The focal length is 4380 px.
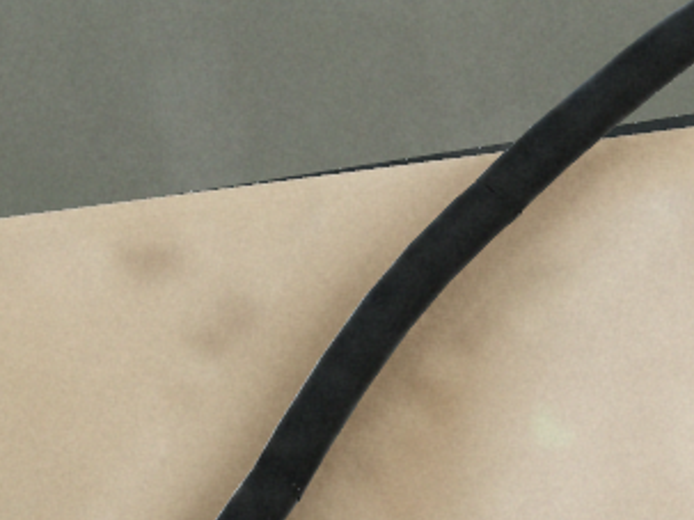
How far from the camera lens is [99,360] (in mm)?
456

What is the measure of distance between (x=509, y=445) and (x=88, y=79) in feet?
2.898

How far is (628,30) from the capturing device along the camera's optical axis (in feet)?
4.382

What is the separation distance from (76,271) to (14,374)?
1.3 centimetres

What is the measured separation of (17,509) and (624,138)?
77mm

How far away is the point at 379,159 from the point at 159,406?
865 mm

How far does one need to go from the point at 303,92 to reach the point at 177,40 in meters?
0.042

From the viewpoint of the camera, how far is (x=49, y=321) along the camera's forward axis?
0.458 metres

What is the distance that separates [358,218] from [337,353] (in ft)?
0.075

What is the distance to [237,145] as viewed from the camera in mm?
1319

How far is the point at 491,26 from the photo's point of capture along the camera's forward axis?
4.384 ft

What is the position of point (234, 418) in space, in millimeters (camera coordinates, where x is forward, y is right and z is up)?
(454, -12, -16)

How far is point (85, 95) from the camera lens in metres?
1.325

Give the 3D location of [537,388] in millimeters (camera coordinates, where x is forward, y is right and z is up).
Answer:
(455, 20, -13)

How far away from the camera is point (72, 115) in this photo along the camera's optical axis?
4.339ft

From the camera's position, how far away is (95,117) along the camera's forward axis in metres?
1.322

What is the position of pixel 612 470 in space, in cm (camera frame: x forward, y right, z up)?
(45.2, 2.7, -2.2)

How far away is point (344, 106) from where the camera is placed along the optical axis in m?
1.324
